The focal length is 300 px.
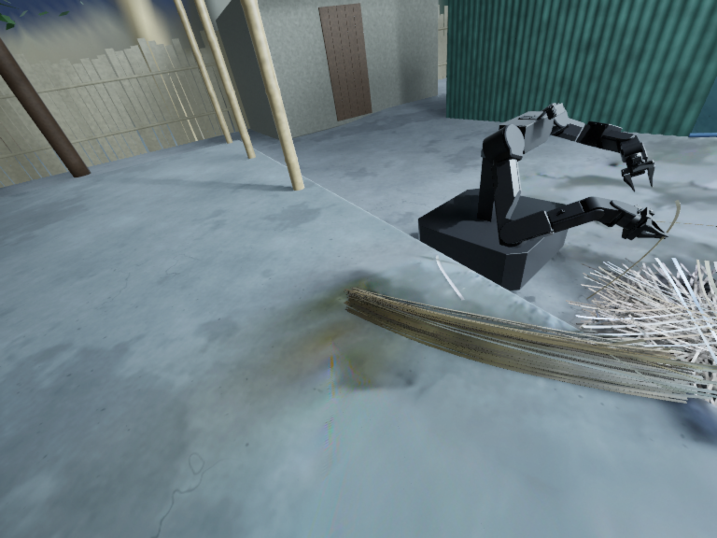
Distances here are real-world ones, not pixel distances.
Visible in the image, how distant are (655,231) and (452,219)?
810 mm

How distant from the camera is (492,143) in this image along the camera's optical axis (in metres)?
1.179

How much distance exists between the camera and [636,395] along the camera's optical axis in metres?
0.636

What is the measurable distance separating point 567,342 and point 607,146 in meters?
1.255

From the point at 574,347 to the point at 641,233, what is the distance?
2.099 feet

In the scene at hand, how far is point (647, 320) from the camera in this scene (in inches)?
44.14

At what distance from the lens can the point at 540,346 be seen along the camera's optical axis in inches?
28.01

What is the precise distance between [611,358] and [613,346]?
4.76 inches

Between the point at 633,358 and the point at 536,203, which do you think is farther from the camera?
the point at 536,203

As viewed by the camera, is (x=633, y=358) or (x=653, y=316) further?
(x=653, y=316)

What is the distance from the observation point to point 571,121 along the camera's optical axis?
140.2 centimetres

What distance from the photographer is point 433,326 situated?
32.95 inches

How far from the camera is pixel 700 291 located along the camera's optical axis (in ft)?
4.005

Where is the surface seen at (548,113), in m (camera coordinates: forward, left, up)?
(1.166, -0.739, 0.605)

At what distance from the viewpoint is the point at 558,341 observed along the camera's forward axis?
705 mm

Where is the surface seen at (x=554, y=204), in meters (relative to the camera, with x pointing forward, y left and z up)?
(1.609, -1.049, 0.348)

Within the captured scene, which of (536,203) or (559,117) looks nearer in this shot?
(559,117)
